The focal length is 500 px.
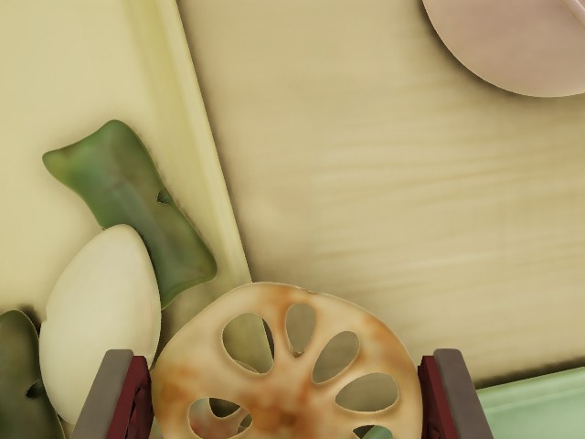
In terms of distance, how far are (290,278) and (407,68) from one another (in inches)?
3.12

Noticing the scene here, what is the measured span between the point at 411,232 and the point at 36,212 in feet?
0.396

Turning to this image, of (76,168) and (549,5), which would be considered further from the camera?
(76,168)

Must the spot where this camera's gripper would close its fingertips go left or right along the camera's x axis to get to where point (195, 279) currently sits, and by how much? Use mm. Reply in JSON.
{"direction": "left", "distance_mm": 27}

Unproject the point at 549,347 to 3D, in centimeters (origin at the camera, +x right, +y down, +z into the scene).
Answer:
(9.3, 4.6, 17.9)

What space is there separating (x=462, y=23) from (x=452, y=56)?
0.083 feet

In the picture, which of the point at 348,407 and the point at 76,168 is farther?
the point at 348,407

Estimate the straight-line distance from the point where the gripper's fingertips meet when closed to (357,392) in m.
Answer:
0.080

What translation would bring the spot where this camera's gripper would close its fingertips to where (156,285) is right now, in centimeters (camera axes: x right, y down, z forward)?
(-3.7, -1.4, 4.1)

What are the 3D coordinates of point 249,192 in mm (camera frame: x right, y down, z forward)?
(-14, -9, 162)

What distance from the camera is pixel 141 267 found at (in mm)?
139

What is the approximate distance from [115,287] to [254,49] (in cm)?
8.4

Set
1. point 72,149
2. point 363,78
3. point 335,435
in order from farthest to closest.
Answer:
point 363,78
point 72,149
point 335,435

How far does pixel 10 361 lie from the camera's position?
0.145 m

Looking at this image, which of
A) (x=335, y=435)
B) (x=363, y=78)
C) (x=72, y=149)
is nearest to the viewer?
(x=335, y=435)

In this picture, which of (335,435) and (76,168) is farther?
(76,168)

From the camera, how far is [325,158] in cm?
16.3

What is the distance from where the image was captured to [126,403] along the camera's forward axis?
88mm

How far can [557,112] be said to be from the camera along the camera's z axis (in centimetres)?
16.9

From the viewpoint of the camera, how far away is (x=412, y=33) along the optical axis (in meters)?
0.161

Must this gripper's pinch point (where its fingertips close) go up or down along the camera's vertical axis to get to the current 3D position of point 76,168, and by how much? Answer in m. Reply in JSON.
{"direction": "up", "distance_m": 0.047}

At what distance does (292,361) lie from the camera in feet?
0.317

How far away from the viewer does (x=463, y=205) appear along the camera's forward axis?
17.0cm

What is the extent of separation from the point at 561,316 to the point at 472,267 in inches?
1.54

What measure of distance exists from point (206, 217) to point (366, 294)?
61mm

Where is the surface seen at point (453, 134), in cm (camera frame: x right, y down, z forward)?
(5.4, -2.8, 16.7)

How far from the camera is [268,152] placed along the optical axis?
0.161 meters
